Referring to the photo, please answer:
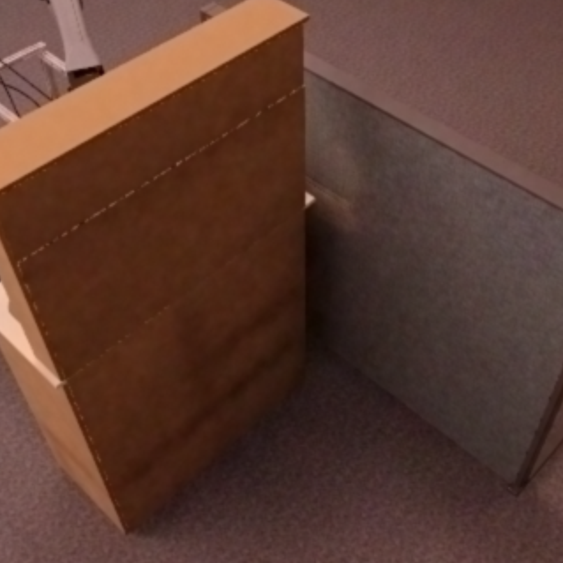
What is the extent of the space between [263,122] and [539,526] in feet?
3.81

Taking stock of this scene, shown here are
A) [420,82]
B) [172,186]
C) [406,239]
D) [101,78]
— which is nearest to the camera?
[101,78]

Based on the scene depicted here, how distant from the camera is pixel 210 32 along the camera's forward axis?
1.32 metres

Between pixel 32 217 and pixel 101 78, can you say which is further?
pixel 101 78

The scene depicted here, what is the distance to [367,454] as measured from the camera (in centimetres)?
198.8

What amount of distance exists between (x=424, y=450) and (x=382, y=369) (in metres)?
0.23

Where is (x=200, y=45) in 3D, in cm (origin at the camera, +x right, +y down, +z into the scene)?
(-13.1, -38.4, 129.6)

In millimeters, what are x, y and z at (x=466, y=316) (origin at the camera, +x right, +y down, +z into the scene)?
(395, 75, 1667)

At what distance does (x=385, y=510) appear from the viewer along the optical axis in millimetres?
1886

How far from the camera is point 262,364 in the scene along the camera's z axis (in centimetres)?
190.5

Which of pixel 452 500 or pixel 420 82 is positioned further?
pixel 420 82

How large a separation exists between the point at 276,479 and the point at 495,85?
1.83 m

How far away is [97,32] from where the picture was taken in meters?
3.31

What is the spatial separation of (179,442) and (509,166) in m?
0.95

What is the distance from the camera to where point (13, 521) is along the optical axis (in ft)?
6.24

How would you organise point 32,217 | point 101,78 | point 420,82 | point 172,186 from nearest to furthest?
1. point 32,217
2. point 101,78
3. point 172,186
4. point 420,82

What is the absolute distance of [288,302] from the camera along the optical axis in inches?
72.31

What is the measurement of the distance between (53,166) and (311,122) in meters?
0.70

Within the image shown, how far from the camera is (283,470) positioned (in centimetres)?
196.6

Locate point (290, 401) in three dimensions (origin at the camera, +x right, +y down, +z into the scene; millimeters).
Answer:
(25, 319, 2099)

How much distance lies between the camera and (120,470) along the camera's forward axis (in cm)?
168.7

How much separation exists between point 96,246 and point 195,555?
897 mm

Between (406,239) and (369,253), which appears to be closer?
(406,239)
